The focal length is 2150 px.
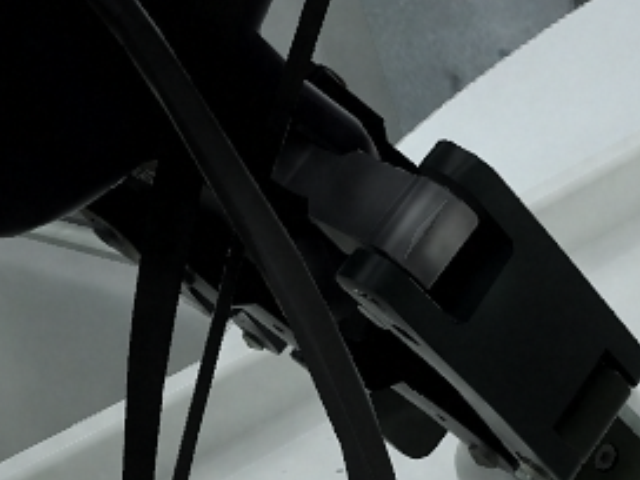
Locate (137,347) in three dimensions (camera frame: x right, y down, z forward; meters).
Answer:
(-0.024, 0.014, 0.291)

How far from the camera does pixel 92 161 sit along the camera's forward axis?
12.04 inches

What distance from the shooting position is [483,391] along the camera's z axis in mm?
309

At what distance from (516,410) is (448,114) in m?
0.400

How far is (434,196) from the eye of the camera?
296 mm

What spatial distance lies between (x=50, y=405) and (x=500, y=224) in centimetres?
161.9

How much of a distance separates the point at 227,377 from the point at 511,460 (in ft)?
0.660

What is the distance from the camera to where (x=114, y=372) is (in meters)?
1.763

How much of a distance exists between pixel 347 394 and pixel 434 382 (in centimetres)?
8.5

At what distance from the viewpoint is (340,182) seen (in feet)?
1.017

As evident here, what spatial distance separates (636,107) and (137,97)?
1.263 feet

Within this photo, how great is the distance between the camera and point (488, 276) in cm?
30.5

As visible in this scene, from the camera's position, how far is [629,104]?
670mm

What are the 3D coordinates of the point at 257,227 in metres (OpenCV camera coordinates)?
(-0.007, -0.002, 0.261)

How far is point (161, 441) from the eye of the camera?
52.9 centimetres

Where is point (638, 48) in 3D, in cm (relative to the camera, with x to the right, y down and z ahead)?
(10.6, -6.4, 70.9)

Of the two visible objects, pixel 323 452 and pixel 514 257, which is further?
pixel 323 452

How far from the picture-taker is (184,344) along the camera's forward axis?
1.644 m

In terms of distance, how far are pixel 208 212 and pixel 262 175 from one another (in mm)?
56
